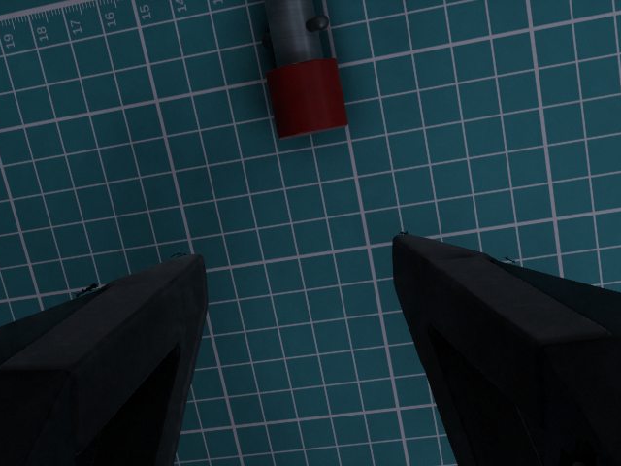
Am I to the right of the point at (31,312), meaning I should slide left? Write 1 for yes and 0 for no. 1
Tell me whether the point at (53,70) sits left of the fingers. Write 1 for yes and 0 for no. 1
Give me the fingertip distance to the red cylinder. roughly 5.9cm
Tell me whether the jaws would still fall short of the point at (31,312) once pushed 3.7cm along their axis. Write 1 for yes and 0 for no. 1
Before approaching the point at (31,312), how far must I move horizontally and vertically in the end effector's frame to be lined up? left 7.7cm, down 6.5cm
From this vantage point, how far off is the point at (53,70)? roughly 23.8cm
